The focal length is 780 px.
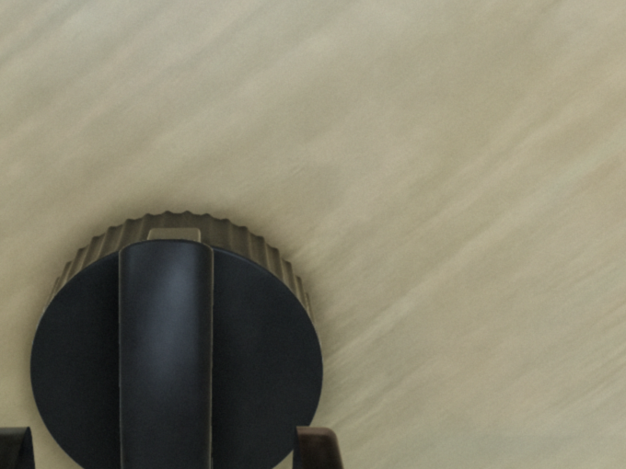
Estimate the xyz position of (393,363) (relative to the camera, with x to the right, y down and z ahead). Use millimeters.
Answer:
(20, 33, 209)

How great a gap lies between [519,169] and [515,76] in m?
0.022

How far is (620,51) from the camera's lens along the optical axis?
0.188m

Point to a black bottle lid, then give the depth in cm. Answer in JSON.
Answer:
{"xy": [162, 380], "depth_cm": 13.1}

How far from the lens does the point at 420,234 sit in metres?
0.197

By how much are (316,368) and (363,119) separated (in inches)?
2.32

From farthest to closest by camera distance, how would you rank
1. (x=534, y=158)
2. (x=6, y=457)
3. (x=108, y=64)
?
(x=534, y=158) > (x=108, y=64) > (x=6, y=457)

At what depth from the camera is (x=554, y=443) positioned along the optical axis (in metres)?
0.223

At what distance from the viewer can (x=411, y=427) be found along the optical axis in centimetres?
21.6

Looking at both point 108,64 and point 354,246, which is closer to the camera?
point 108,64

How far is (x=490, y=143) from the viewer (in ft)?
0.629

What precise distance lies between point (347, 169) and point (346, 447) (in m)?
0.077

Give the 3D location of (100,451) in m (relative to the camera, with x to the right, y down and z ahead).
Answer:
(-0.050, 0.052, 0.184)

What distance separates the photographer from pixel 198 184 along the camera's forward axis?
0.186m

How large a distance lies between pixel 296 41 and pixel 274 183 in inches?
1.33

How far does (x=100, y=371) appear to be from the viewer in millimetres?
176

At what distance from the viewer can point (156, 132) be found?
0.592 feet

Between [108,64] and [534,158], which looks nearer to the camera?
[108,64]
